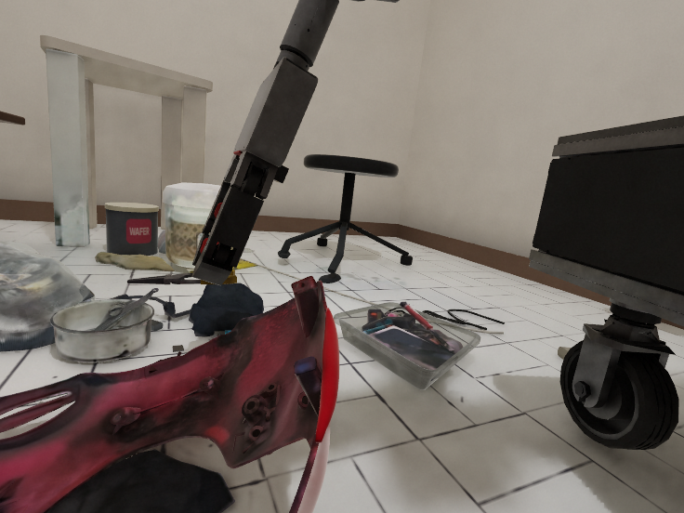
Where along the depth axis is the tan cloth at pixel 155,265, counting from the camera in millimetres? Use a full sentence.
The tan cloth at pixel 155,265 has a depth from the camera of 1042 mm.
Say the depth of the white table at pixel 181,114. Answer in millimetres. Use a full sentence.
By my estimate, the white table at pixel 181,114 is 1632 mm from the camera.
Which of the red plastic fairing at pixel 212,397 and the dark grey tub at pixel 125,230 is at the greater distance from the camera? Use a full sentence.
Given the red plastic fairing at pixel 212,397 and the dark grey tub at pixel 125,230, the farther one from the lens is the dark grey tub.
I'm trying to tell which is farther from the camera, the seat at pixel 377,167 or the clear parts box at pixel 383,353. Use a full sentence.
In terms of distance to the camera, between the seat at pixel 377,167 and the clear parts box at pixel 383,353 the larger belongs to the seat.
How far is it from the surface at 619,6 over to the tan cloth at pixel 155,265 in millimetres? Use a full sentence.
The direct distance between the surface at 619,6 and the tan cloth at pixel 155,265 works out to 1776 mm.
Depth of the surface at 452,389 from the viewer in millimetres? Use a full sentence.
From where the picture was taken, the surface at 452,389 is about 585 mm away.
